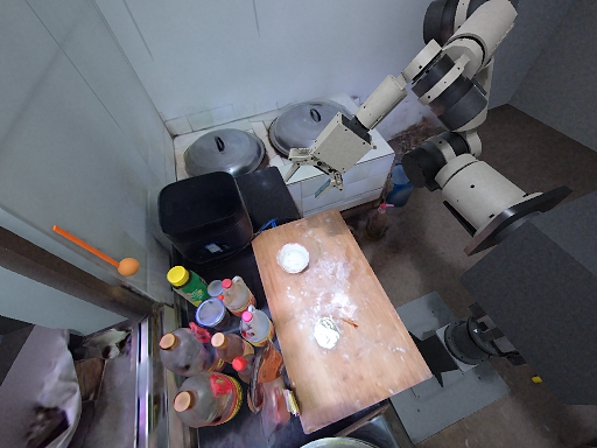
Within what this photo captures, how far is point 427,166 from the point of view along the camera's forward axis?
63.2 cm

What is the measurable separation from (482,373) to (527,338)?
0.843 metres

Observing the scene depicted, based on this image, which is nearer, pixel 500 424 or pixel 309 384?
pixel 309 384

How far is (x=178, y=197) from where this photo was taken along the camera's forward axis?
0.873 m

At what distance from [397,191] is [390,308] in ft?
3.940

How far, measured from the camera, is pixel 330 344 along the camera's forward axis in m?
0.729

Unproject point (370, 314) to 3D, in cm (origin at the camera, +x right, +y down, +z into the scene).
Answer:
(23.5, 29.7, 79.9)

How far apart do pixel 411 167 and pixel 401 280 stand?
1216 millimetres

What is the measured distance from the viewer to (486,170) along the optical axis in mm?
559

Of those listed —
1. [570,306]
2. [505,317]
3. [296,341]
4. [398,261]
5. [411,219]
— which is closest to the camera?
[570,306]

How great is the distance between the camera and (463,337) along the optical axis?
2.495ft

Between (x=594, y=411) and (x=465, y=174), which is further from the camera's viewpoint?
(x=594, y=411)

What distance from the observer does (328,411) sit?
0.662m

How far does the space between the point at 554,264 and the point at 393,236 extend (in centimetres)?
152.1

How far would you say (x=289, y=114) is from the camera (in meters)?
1.489

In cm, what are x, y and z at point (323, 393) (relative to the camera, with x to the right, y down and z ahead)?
(7.1, 47.7, 68.5)

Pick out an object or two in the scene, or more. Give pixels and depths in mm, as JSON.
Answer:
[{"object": "white bowl", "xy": [300, 258], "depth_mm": 901}, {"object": "large clear bottle", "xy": [225, 390], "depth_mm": 581}, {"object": "black rice cooker", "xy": [202, 233], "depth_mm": 825}, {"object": "translucent bottle", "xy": [260, 323], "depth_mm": 680}, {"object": "wooden board", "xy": [348, 287], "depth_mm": 857}]

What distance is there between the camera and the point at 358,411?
0.658m
